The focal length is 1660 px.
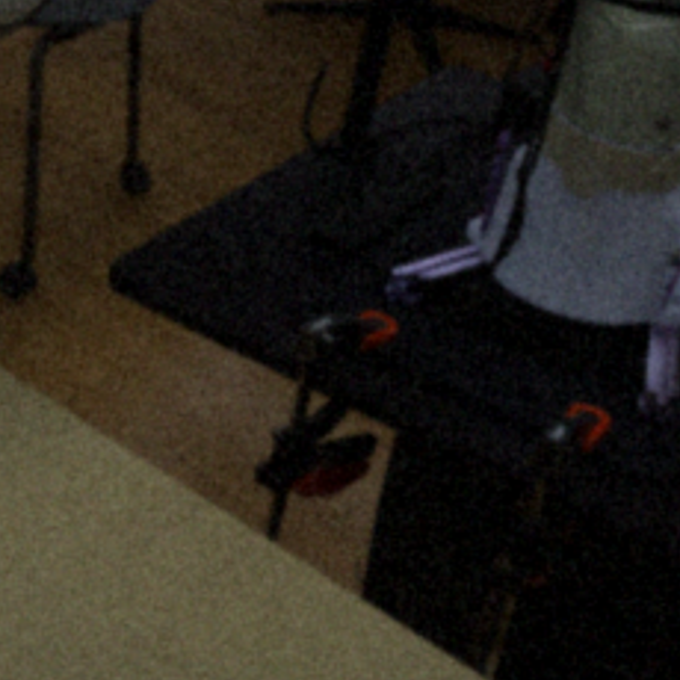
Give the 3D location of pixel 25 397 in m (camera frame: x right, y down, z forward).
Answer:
(-0.225, 0.041, 1.183)

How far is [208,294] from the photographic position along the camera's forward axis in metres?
1.29

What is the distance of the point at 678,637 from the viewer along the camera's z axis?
176.2 centimetres

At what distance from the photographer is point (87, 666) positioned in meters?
0.97

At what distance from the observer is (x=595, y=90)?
1.19 meters

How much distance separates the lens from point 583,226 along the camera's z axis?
1230 mm

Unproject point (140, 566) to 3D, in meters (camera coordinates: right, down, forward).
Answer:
(-0.127, 0.144, 1.059)

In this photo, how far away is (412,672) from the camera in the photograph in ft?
3.38

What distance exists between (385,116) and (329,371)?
1.567 feet

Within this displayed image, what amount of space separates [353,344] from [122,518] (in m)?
0.24

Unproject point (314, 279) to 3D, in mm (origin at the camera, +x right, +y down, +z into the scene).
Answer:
(-20, -49, 1342)

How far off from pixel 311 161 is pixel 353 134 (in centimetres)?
4.5

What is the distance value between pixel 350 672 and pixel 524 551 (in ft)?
0.65

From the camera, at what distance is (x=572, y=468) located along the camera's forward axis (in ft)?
3.89

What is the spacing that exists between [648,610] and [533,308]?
0.802 ft

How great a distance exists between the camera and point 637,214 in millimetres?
1226

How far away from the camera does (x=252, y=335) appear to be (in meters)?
1.25

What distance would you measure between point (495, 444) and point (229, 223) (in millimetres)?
334
